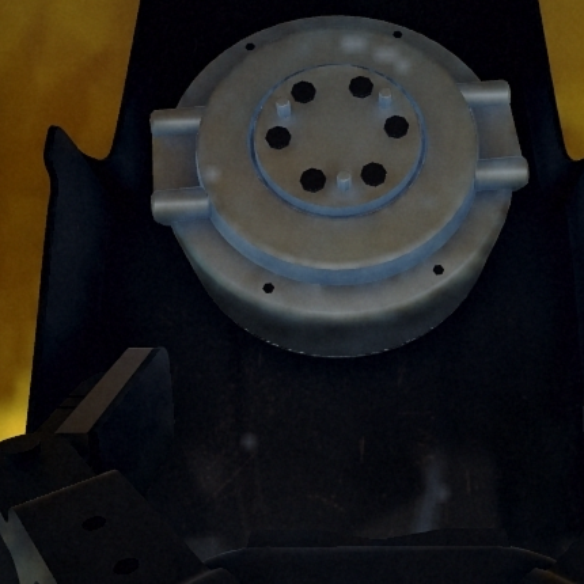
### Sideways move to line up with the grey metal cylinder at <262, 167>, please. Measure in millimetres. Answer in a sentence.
The side-to-side move that centers the gripper on the grey metal cylinder at <262, 167> is 28 millimetres to the left.

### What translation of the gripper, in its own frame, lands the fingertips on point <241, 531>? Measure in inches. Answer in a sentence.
The hand-frame displacement from the fingertips to point <241, 531> is 1.4 inches to the left, 2.2 inches down and 0.9 inches forward.

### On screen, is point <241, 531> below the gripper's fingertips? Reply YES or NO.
YES.

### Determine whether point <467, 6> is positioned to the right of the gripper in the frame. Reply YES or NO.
YES

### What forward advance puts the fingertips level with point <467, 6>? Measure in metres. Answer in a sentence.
In the pointing direction, the distance still to close between the jaws and point <467, 6> is 0.129 metres.

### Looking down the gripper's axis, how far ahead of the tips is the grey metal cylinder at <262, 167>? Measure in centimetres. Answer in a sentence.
The forward distance from the fingertips along the gripper's pointing direction to the grey metal cylinder at <262, 167> is 3.5 centimetres.

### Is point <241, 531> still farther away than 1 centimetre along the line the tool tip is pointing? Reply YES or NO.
YES

